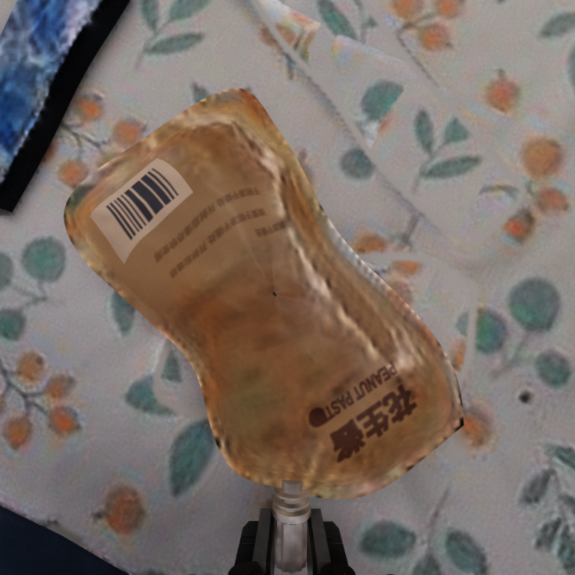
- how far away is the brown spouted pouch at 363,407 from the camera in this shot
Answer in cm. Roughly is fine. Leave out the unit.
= 15
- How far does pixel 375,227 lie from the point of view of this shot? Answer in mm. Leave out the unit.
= 234
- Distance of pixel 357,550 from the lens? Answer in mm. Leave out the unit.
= 221
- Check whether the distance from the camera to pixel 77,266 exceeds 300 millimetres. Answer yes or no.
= No
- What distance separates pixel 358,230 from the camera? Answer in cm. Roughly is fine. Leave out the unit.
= 23
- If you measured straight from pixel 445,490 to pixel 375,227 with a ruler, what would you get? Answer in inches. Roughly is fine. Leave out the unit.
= 7
